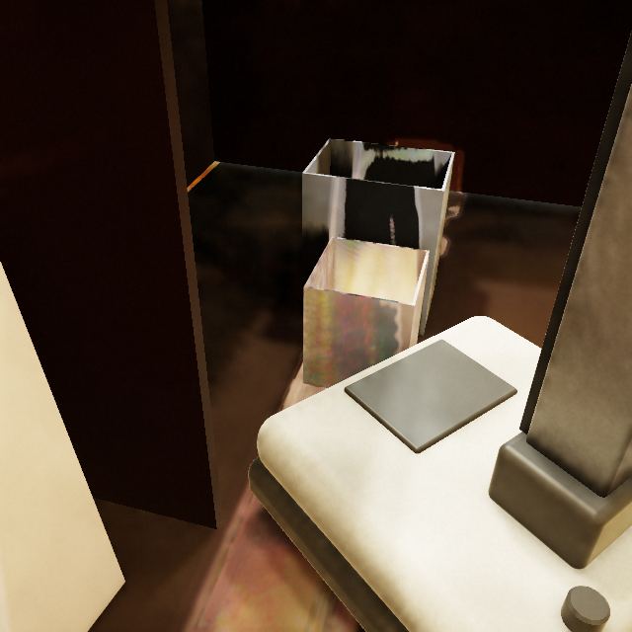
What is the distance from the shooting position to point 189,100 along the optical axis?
185.9 centimetres

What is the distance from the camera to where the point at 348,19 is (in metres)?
1.761

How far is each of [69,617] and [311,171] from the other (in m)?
0.862

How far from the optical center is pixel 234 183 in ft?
6.480

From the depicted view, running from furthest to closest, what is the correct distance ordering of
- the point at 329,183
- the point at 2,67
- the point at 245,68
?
the point at 245,68 → the point at 329,183 → the point at 2,67

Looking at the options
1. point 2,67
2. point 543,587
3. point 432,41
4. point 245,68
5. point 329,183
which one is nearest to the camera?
point 2,67

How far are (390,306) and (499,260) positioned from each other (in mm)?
665

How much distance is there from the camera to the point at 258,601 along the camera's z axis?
33.03 inches

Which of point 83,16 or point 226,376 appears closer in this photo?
point 83,16

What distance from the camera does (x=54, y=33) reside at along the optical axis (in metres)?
0.564

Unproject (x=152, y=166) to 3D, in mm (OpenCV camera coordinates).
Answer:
(-160, -146, 614)

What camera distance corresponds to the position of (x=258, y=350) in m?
1.284

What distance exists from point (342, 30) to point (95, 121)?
1364mm

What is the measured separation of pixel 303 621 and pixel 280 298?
0.764 meters

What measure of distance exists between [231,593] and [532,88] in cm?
151.4

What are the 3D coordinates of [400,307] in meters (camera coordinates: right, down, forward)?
(0.141, -0.014, 1.044)

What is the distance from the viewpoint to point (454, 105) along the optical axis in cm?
181.1

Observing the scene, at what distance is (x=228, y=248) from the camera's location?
1.630 m

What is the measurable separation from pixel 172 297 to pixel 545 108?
143.3cm

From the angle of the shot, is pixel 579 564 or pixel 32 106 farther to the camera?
pixel 579 564

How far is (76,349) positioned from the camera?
0.793 meters

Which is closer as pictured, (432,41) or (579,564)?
(579,564)

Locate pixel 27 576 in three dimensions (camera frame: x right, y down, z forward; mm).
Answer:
(-325, 293, 706)
